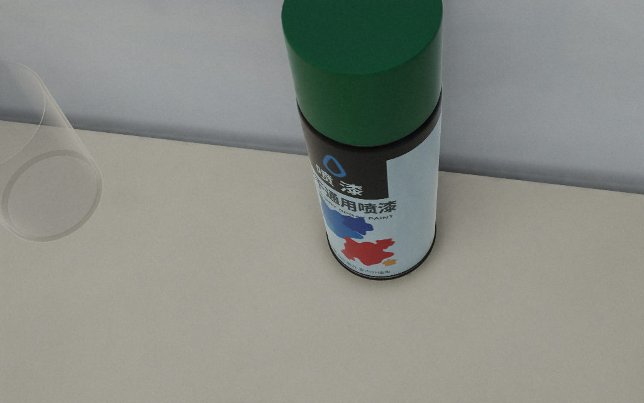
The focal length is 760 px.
The estimated depth of the spray can at (385, 241) from the camera is three hundred ninety-eight millimetres.
The estimated depth of the surface at (612, 96) from the camera is three hundred ninety-four millimetres.
The estimated depth of the surface at (347, 18) from the camera is two hundred eighty-five millimetres.
The estimated depth of the surface at (404, 198) from the camera is three hundred sixty millimetres.
